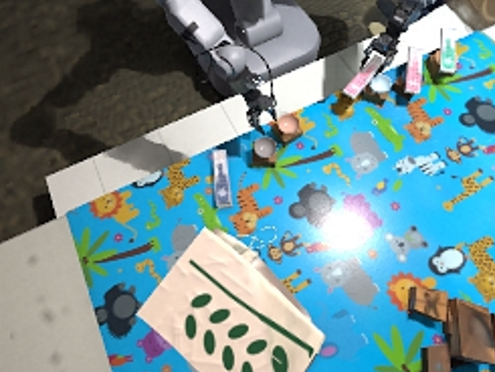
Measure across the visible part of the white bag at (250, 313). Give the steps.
Real span ~ 35.7 cm
Edges: (198, 369), (280, 282)
Span in the image = sqrt((280 - 198)**2 + (369 - 282)**2) = 120 px
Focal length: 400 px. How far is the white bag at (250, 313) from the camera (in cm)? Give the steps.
Depth = focal length * real span / span in the image = 400 * 35.7 / 120 = 119.0 cm
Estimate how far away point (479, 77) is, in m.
1.513
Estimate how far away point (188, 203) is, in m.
1.382
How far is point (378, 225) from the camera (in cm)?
129.4
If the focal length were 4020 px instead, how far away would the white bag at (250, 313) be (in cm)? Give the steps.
Depth = focal length * real span / span in the image = 4020 * 35.7 / 120 = 1196.0 cm
